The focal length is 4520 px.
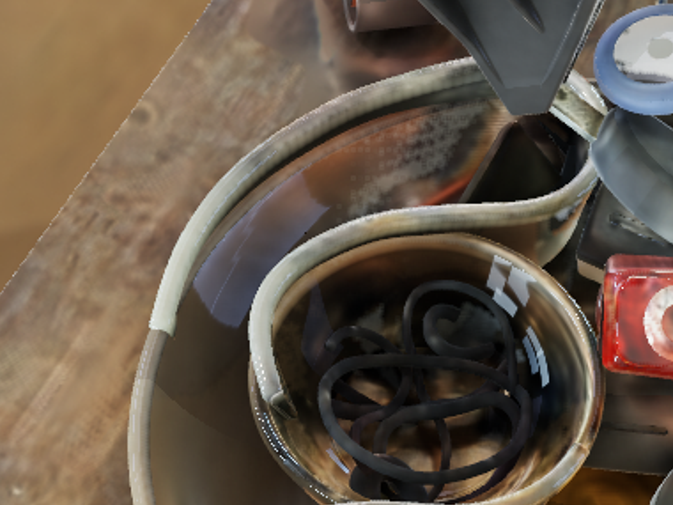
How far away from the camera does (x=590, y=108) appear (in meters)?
1.230

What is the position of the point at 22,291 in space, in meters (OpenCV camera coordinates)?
(-0.094, 0.012, 1.351)

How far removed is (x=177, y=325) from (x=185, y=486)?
4.9 cm

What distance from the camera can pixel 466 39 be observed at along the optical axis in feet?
3.966

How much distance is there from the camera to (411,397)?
132.5 cm

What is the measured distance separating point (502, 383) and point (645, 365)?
5.2 centimetres

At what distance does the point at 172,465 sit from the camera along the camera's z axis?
4.209 feet

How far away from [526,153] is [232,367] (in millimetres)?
115

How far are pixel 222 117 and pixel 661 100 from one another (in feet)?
0.709

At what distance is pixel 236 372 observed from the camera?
1.317 meters

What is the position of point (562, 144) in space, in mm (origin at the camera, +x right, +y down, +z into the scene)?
(68, -33, 1366)

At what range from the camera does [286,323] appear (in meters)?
1.305

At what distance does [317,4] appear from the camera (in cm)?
142.5

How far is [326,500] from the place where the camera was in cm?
126.7

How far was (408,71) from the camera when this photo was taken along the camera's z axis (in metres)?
1.414

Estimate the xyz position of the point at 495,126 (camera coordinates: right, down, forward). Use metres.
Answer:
(0.048, -0.038, 1.367)
